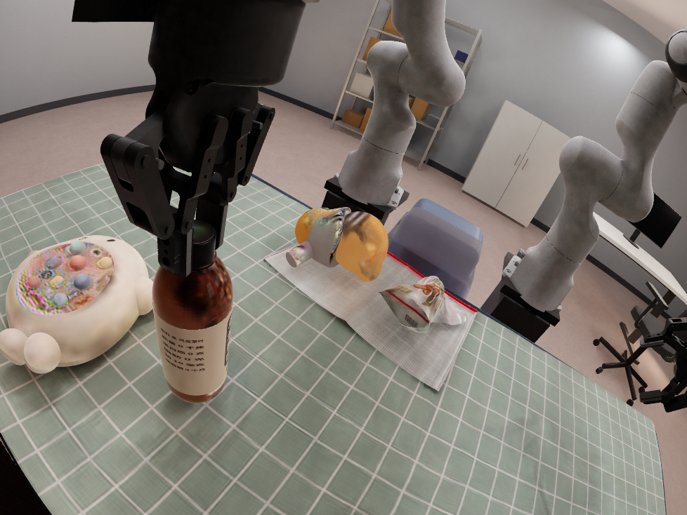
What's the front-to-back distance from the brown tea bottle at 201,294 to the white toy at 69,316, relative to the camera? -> 0.063 m.
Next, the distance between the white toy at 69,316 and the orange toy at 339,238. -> 0.383 m.
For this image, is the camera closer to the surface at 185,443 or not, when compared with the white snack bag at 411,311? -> Yes.
